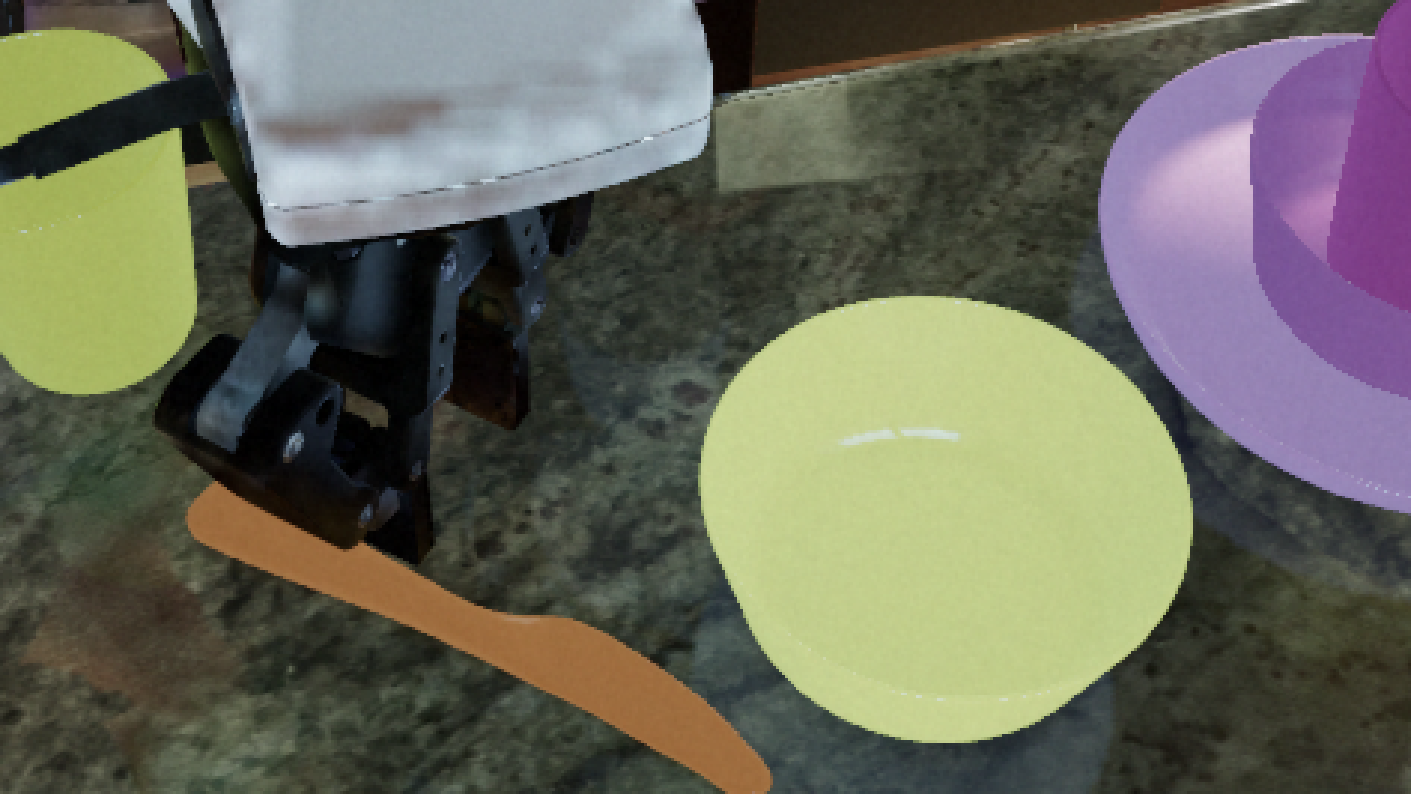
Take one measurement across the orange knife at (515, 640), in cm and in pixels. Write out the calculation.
Physical size: about 16.5 cm
Edges: (203, 492), (757, 756)
Size in pixels = sqrt((757 - 203)^2 + (756 - 492)^2) = 614 px
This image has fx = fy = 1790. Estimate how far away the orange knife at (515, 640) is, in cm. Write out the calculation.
Distance from the camera = focal length * physical size / size in pixels = 1790 * 16.5 / 614 = 48.1 cm
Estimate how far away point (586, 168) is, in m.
0.242
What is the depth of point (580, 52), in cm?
23.8
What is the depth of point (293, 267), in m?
0.335
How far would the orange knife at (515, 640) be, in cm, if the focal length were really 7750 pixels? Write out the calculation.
Distance from the camera = focal length * physical size / size in pixels = 7750 * 16.5 / 614 = 208.3 cm
